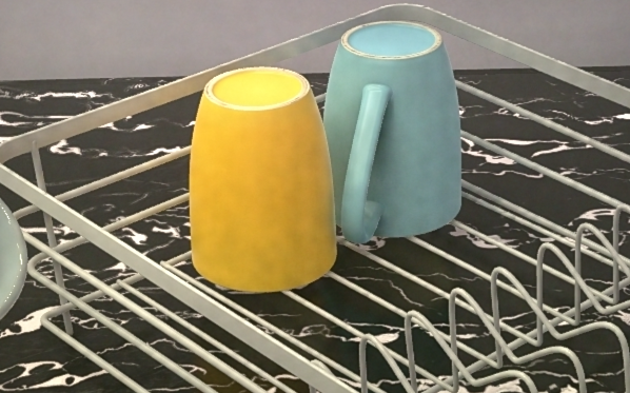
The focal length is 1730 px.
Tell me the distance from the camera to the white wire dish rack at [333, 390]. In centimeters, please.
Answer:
70.1 centimeters
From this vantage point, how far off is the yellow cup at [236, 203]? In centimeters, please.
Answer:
91.2 centimeters
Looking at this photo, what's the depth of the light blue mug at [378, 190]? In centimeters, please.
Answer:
97.1 centimeters
